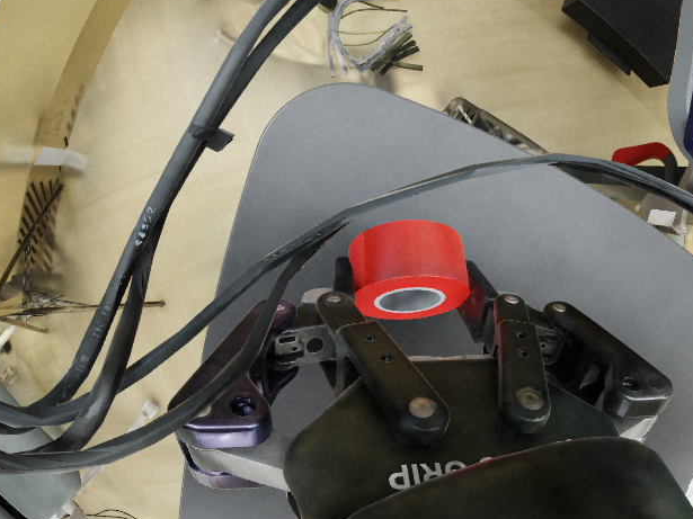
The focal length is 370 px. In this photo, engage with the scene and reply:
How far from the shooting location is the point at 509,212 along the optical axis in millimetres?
203

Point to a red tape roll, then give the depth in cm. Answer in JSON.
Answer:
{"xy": [402, 257], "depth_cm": 13.6}

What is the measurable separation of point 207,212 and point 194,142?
2.961 ft

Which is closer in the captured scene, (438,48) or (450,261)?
(450,261)

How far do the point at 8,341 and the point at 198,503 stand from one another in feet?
4.28

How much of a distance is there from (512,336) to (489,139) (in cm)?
13.7

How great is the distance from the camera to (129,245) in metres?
0.08

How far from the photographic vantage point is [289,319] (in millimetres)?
113

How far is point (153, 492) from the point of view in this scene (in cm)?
110.5

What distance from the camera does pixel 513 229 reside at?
0.675 ft

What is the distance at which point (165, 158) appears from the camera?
2.871 ft

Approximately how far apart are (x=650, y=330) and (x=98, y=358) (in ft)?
4.29

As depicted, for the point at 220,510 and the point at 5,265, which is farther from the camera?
the point at 5,265

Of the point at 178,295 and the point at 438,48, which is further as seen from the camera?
the point at 178,295

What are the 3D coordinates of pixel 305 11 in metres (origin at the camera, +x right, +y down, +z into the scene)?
(-0.009, -0.053, 0.068)

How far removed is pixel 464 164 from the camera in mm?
197

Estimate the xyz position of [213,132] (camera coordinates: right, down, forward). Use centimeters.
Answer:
(-2.9, -2.8, 7.5)

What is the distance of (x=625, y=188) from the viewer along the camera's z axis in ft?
1.96
